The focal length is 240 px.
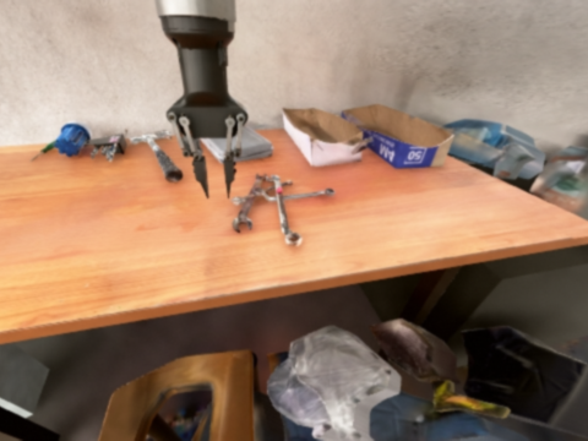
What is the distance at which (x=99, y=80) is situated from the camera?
56.5cm

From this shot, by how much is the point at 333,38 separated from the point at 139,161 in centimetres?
62.0

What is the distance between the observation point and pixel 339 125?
24.97 inches

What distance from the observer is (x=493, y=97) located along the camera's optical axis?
0.947 m

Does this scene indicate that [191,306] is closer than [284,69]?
Yes

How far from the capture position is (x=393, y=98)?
0.836 meters

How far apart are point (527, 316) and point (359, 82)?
85.9 cm

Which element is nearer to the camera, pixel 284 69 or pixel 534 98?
pixel 284 69

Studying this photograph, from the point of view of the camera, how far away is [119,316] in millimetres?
227

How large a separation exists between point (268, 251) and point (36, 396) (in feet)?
3.518

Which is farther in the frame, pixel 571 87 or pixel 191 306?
pixel 571 87

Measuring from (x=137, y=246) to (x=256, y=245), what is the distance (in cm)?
16.2

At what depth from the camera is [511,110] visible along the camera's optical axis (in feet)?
3.304

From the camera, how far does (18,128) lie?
0.565 meters

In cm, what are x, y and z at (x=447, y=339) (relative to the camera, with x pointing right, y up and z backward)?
(43.3, -34.7, -74.2)

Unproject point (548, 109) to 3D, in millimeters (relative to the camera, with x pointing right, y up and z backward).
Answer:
(984, 438, -1055)

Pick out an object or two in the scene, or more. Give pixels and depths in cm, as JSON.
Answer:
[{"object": "white cardboard box", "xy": [319, 130], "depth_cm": 75.0}, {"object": "black bag", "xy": [572, 404], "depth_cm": 52.2}, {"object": "blue cardboard box", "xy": [409, 146], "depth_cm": 52.0}, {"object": "combination spanner", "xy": [281, 207], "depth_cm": 38.3}]

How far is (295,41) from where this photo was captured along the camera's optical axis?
0.653m
